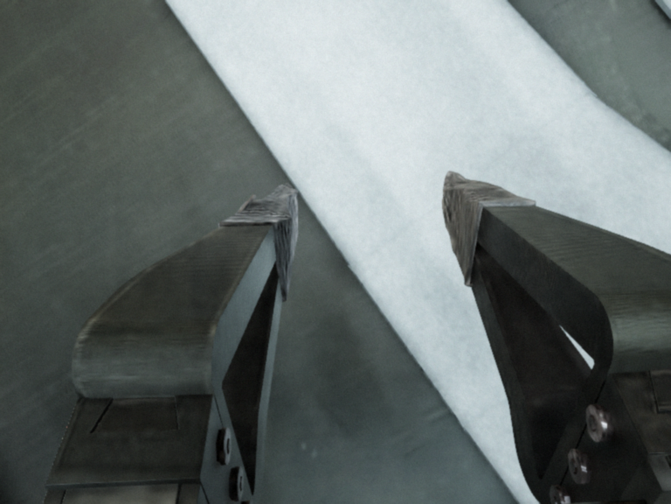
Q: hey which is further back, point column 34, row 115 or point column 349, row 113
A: It would be point column 34, row 115.
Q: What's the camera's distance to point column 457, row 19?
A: Looks like 236 mm.
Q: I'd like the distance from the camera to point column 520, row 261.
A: 100 mm from the camera.
